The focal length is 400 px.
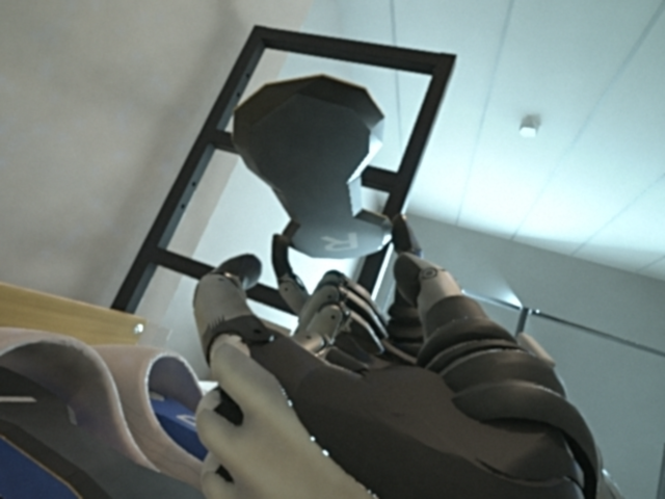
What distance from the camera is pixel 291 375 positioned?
90 millimetres

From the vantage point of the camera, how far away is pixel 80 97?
0.406 metres

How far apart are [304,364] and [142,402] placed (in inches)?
8.74

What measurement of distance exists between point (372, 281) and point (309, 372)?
357 mm

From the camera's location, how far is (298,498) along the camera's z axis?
0.276ft

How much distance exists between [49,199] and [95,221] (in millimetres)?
62

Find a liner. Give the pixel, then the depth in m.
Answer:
[303, 131], 0.128 m

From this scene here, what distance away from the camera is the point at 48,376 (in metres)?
0.257

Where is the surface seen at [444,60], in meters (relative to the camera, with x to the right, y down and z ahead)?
(0.144, -0.242, 0.519)

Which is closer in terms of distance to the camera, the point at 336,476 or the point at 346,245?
the point at 336,476

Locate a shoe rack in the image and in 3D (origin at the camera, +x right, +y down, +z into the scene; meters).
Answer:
(75, 324), at (-0.257, 0.075, 0.404)

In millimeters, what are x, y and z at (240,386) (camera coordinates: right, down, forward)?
(-21, 31, 91)

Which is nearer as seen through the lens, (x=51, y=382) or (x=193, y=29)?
(x=51, y=382)

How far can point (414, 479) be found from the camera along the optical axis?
0.235ft

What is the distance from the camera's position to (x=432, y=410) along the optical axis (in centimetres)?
8.3

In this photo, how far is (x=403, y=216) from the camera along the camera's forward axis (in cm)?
25.8

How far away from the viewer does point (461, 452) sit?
7.3 cm

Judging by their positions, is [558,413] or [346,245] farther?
[346,245]

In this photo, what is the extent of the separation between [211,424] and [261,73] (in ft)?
2.244
